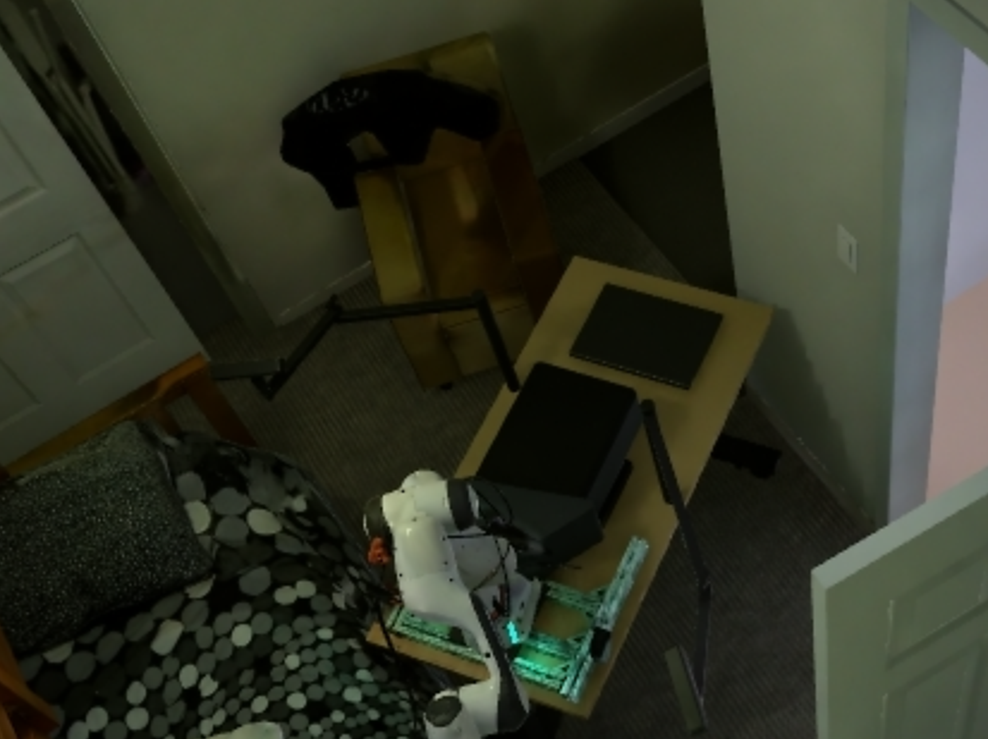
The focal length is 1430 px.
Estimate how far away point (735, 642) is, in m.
4.087
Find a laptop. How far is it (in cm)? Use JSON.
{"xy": [625, 326], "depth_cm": 371.8}
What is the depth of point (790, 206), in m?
3.362
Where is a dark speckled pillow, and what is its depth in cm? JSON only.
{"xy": [89, 520], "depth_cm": 346.5}
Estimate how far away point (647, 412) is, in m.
3.103
